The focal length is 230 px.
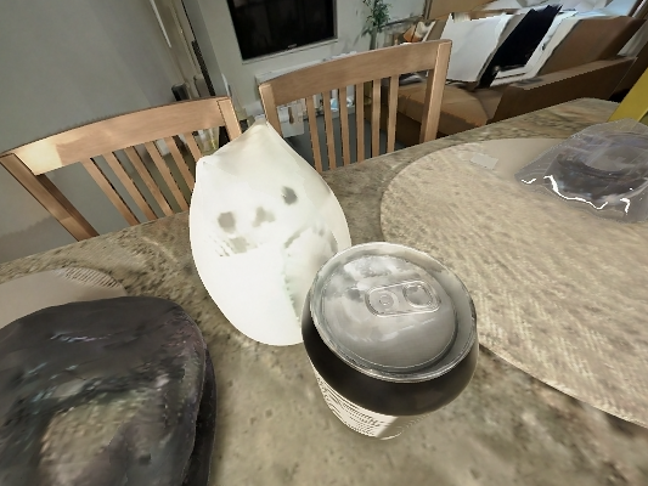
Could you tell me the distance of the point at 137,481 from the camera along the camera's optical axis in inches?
4.10

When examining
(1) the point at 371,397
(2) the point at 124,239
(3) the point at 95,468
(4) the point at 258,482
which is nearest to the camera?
(1) the point at 371,397

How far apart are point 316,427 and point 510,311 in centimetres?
17.4

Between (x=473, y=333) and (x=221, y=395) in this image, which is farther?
(x=221, y=395)

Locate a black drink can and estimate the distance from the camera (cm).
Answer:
[407, 350], 7.7 cm

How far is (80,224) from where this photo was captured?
47.7 cm

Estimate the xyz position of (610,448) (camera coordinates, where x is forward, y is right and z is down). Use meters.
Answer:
(0.151, 0.158, 0.116)

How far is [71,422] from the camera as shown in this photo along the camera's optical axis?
4.00 inches

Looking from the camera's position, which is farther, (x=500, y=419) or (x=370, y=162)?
(x=370, y=162)

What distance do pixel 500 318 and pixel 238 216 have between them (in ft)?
0.697

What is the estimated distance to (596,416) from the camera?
16.2cm

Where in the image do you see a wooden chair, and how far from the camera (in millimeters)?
[399, 61], 585 millimeters

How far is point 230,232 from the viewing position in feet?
0.373

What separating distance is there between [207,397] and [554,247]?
0.331m

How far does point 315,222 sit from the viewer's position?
0.439 feet

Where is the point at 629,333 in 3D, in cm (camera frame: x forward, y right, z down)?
(18.9, 20.9, 6.3)

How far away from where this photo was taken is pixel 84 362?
133 mm

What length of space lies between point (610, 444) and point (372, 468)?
135mm

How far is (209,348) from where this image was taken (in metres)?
0.195
